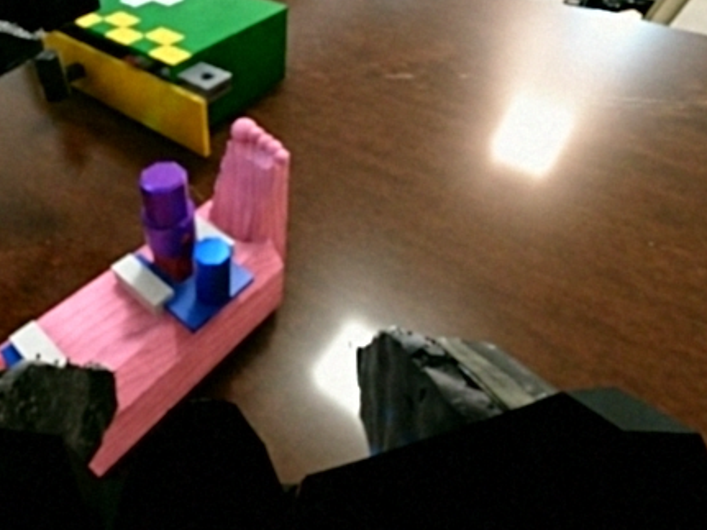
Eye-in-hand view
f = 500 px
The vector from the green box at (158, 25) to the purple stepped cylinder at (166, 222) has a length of 19.3 cm.
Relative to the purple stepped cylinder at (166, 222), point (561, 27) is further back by 31.1 cm.
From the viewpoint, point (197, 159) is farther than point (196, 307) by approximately 11.3 cm.
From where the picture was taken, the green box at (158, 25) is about 27.6 cm away.
